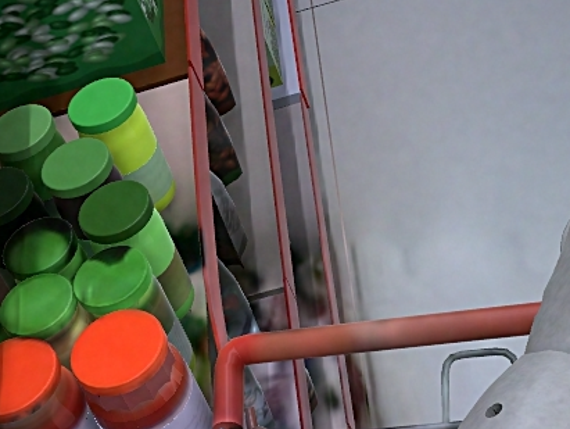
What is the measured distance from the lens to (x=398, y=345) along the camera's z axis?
1209 millimetres

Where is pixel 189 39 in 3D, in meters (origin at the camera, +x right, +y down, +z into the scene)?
(-0.108, -0.197, 1.699)

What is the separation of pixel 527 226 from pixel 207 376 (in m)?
1.255

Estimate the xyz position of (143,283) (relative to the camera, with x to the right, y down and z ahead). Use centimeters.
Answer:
(-12.0, 5.9, 127.8)

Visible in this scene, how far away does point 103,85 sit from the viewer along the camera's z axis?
58.33 inches

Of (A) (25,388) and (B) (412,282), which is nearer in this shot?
(A) (25,388)

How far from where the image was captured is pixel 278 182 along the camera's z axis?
2.081 metres

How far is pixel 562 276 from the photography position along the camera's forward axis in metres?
0.840

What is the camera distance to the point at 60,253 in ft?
4.369

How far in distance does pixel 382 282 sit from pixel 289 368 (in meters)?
0.712

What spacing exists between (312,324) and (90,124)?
0.931 metres

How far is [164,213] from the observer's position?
1.534 metres

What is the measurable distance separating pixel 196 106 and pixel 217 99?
1.826 feet

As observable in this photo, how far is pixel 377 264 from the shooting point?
100.86 inches

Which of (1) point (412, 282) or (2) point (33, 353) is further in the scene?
(1) point (412, 282)

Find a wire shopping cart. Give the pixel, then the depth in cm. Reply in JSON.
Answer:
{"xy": [361, 338], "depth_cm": 121.4}

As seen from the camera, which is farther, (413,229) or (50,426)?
(413,229)

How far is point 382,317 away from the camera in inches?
97.60
